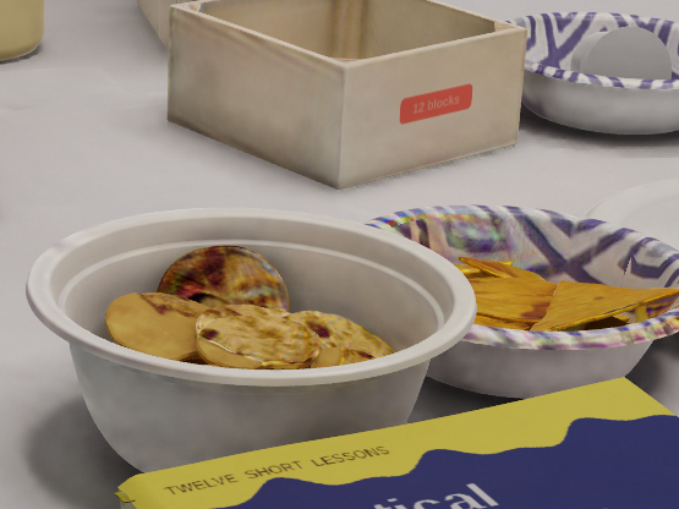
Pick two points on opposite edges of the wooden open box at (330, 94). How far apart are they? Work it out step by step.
Physical size ≈ 18.4 cm
Edge pixels: (167, 94), (522, 94)
Size in pixels = 522 − 167 = 355 px
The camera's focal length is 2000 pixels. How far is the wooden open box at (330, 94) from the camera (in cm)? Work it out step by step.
Depth = focal length × physical size / size in pixels = 2000 × 18.4 / 355 = 103.7 cm
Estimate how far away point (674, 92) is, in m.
1.06
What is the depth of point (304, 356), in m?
0.70
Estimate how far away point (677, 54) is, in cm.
115.5
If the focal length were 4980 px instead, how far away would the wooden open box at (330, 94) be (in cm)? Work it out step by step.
Depth = focal length × physical size / size in pixels = 4980 × 18.4 / 355 = 258.1 cm
